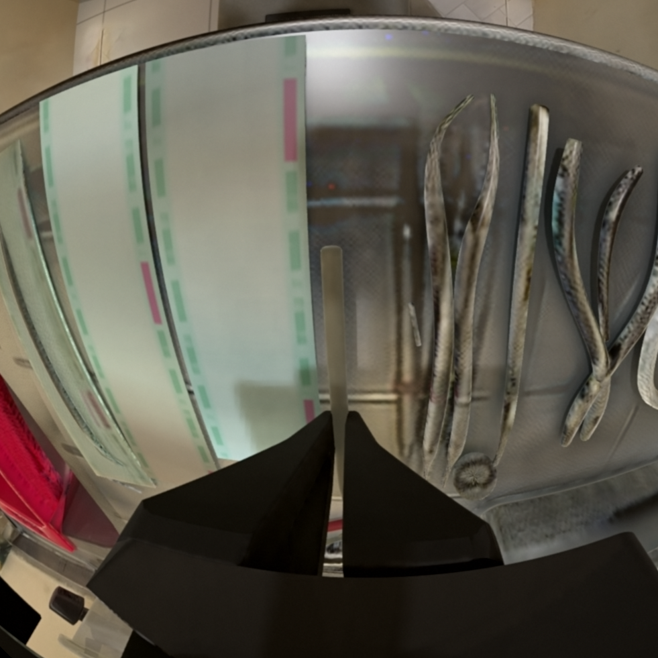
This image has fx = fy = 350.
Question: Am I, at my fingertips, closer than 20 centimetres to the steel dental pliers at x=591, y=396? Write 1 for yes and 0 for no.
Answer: 1

